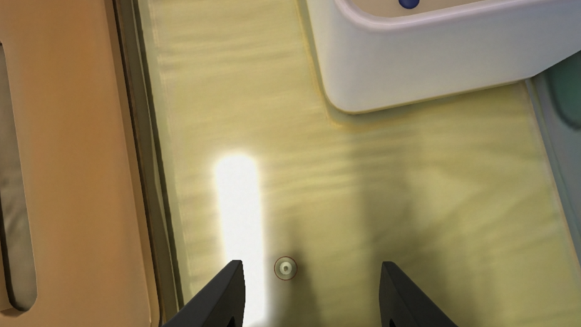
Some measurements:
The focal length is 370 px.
From the camera, how far is point <131, 304>, in cm?
=> 15.2 cm
distance camera point <456, 20>
(in cm)
=> 9.7 cm
Checking: how far is point <162, 200> from my camera right now, in cm?
=> 18.3 cm
